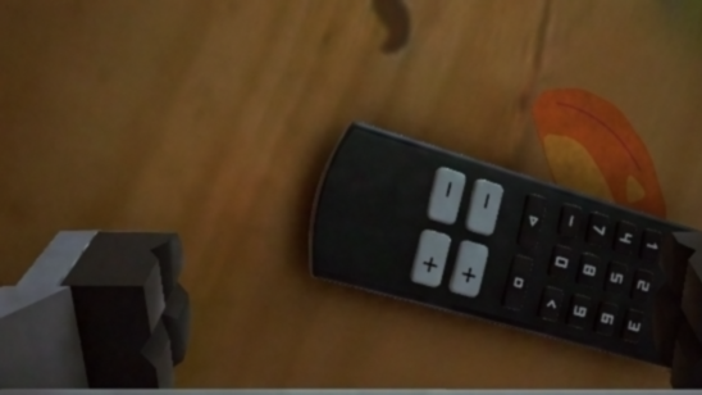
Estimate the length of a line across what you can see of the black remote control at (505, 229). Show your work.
Actual size ≈ 3.7 cm
Endpoints: (483, 320), (520, 173)
Size in the image = √((520 - 483)² + (320 - 173)²) = 152 px
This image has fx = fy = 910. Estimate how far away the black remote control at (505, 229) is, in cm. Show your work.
Distance = focal length × actual size / size in the image = 910 × 3.7 / 152 = 22.2 cm
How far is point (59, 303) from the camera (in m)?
0.101
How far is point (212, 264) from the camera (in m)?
0.208
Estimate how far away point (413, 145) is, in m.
0.212
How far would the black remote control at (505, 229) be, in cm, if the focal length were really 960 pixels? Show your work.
Distance = focal length × actual size / size in the image = 960 × 3.7 / 152 = 23.4 cm
